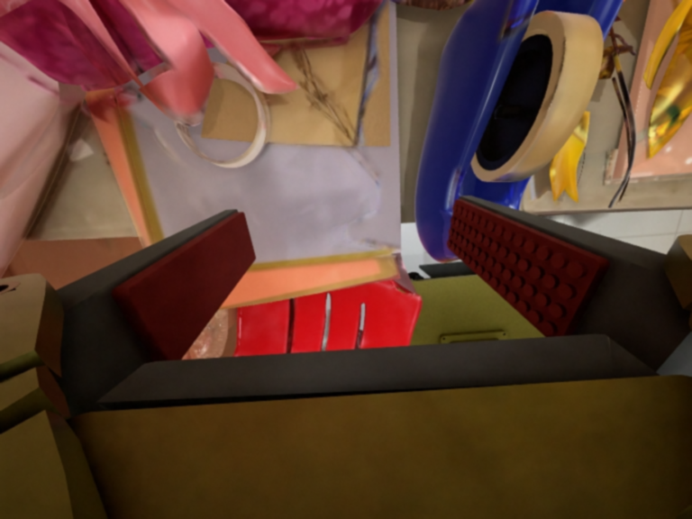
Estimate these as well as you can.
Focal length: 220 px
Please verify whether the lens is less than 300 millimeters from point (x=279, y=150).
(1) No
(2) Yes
(2)
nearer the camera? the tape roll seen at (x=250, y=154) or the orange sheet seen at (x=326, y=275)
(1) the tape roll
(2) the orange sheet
(1)
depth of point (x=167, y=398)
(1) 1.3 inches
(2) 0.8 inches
(2)
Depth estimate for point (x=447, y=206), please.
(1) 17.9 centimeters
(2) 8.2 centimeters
(1)
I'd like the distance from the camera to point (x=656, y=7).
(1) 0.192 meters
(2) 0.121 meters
(1)
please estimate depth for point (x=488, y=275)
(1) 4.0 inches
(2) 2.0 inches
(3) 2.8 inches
(3)
